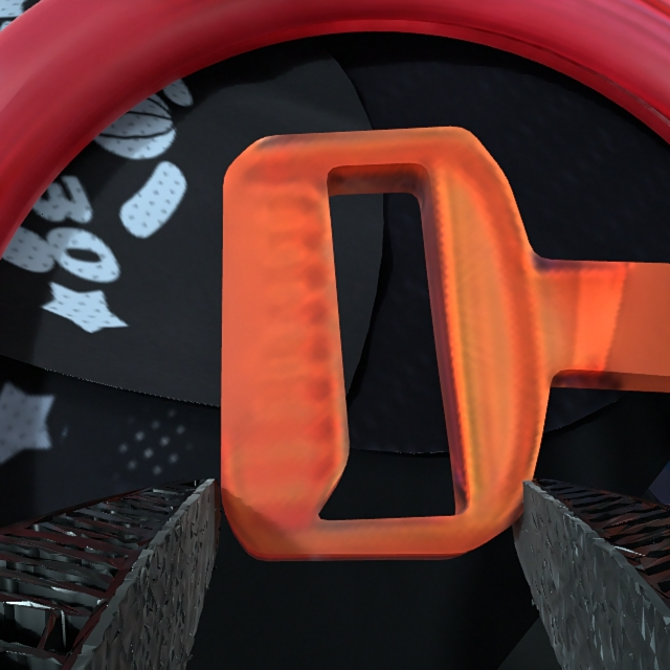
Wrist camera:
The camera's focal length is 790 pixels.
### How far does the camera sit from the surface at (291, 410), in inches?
Around 5 inches

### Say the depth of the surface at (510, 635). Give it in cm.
Around 21 centimetres

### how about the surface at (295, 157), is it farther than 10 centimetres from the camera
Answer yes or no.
Yes

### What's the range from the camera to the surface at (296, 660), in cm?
Around 21 centimetres

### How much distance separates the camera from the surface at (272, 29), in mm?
Around 226 millimetres

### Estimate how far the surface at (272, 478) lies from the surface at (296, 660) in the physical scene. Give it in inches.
Around 4 inches

